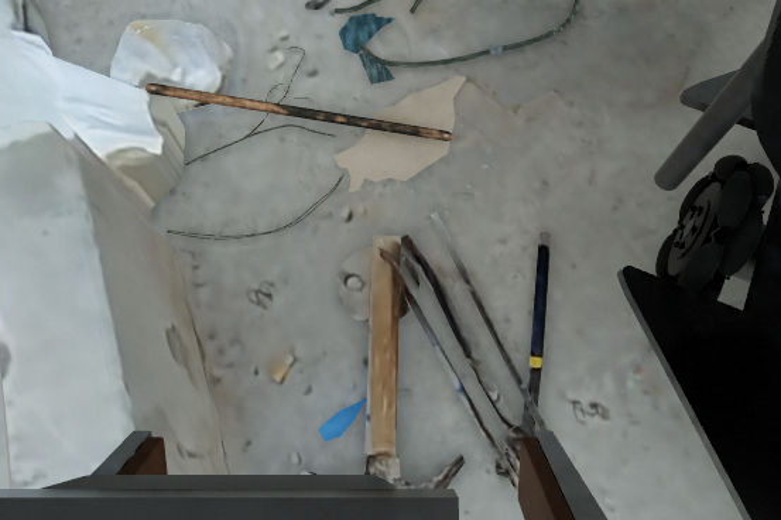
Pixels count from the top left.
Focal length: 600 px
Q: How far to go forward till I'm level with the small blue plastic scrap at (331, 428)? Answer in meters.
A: 0.37 m.
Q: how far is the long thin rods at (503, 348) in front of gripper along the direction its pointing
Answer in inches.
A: I'd say 15 in.
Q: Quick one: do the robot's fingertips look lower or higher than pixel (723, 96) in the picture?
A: In the picture, the robot's fingertips appear lower than pixel (723, 96).
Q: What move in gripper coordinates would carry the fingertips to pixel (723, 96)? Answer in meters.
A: The hand-frame displacement from the fingertips to pixel (723, 96) is 0.21 m right, 0.09 m up and 0.27 m forward.
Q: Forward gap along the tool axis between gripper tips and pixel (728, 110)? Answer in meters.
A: 0.27 m more.
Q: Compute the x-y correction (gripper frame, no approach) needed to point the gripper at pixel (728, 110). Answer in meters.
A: To center pixel (728, 110) on the tool axis, the gripper moves 0.22 m right and 0.08 m up.
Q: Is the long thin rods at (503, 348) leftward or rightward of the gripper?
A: It's right for the long thin rods at (503, 348).
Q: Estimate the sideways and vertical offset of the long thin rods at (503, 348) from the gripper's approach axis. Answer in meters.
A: The gripper should go 0.11 m right and 0.12 m down.
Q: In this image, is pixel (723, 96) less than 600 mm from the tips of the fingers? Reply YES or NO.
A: YES.
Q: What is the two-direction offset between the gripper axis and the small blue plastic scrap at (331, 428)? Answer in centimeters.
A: In the gripper frame, pointing the fingers straight at the small blue plastic scrap at (331, 428) calls for a shift of 5 cm left and 19 cm down.
